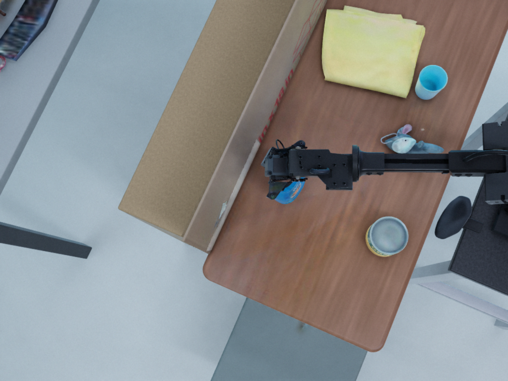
how wide would u say the yellow cloth is
A. 10cm B. 18cm
B.
Could you tell me the width of the light blue cup?
A. 2cm B. 5cm C. 10cm D. 1cm
B.
Find the distance between the light blue cup and the camera.
A. 110cm B. 33cm C. 199cm D. 60cm
A.
The length of the light blue cup is what?
A. 11cm B. 7cm C. 19cm
B.
